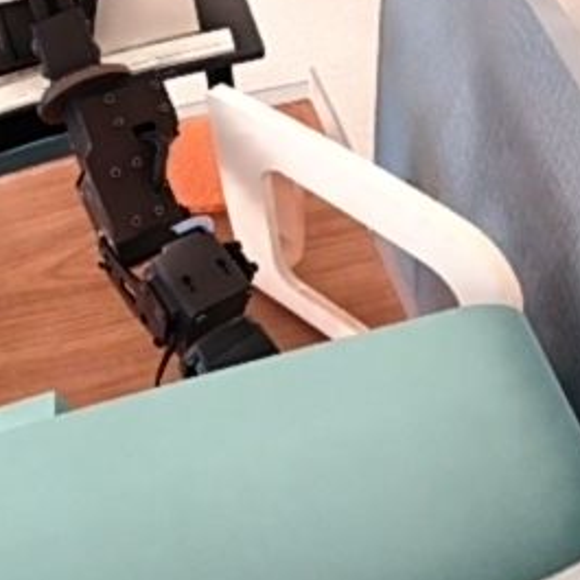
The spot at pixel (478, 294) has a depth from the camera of 9 inches.
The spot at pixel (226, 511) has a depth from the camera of 6 inches.
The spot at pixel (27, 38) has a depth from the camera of 21 inches.
